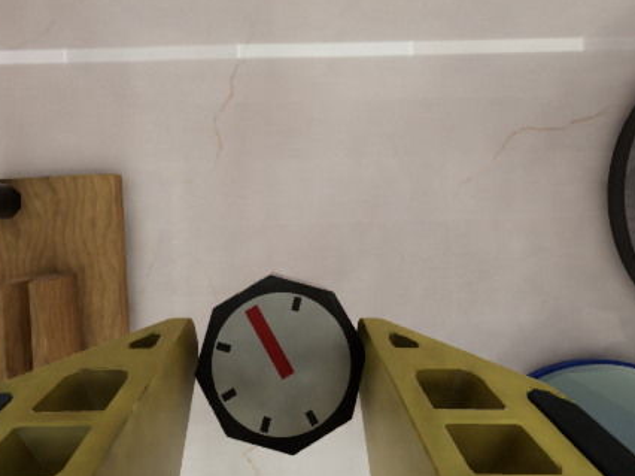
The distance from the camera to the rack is 10.4 inches.
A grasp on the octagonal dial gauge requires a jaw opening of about 1.3 inches.
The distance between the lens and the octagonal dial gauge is 3.1 inches.
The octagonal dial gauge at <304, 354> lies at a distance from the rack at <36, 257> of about 10.1 inches.
